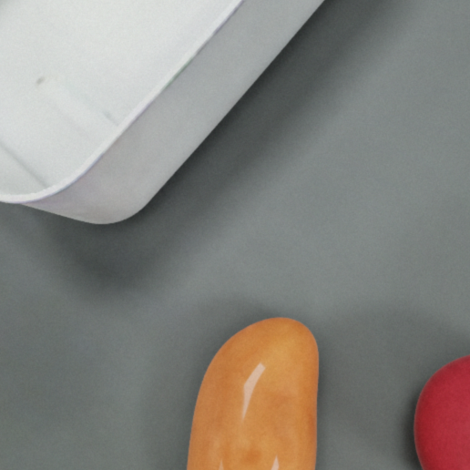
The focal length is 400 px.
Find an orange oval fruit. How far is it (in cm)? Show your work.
Pixel: (268, 425)
Endpoints: (191, 433), (316, 436)
Size in pixels = √((316 − 191)² + (436 − 433)²) = 125 px
Real size ≈ 6.2 cm
Distance from the camera = focal length × real size / size in pixels = 400 × 6.2 / 125 = 19.8 cm
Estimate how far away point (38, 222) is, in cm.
26.0
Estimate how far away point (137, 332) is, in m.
0.248
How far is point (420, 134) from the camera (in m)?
0.234
